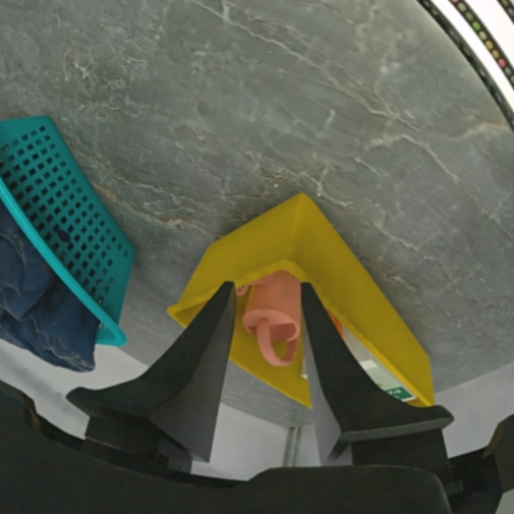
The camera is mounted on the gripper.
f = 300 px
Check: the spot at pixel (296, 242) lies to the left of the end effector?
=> no
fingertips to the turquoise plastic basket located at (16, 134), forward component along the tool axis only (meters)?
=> about 0.094 m
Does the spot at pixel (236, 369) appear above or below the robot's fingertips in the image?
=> below
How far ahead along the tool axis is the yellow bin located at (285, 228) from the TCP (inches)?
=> about 2.8 in
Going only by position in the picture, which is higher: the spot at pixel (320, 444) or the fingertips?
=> the fingertips
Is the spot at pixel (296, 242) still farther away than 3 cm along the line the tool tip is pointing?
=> yes
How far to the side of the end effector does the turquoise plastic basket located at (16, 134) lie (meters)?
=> 0.225 m left
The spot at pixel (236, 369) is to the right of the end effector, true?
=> no
